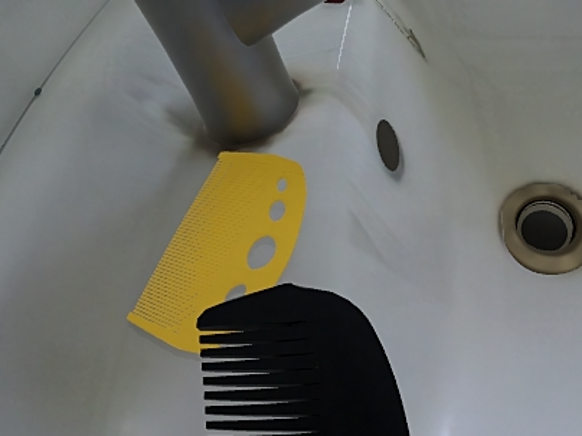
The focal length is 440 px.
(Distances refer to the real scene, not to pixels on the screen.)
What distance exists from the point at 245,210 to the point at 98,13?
0.14 m

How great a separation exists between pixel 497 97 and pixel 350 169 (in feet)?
0.63

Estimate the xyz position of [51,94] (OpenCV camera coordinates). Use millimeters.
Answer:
(-109, -57, 173)

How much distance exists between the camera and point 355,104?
204 mm

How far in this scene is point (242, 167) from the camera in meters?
0.19

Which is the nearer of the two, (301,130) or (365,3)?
(301,130)

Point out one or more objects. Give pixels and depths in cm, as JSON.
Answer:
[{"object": "yellow comb", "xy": [235, 203], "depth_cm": 17.6}, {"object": "brass sink drain", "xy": [529, 259], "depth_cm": 23.9}, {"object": "black comb", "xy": [320, 394], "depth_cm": 7.1}, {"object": "grey metal tap", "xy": [216, 61], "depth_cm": 16.3}]

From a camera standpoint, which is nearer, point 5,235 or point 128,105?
point 5,235

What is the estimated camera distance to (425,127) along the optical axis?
10.48 inches

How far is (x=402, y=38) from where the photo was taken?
0.916ft

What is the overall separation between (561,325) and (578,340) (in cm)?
1.4

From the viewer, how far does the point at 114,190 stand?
18.2 centimetres

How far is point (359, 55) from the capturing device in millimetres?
223

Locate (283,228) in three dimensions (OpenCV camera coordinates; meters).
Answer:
(-0.003, 0.004, 0.160)

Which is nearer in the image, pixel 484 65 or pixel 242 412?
pixel 242 412

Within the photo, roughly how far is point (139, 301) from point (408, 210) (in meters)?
0.14

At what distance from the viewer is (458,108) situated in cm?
30.2

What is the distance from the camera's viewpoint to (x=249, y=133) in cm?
19.5
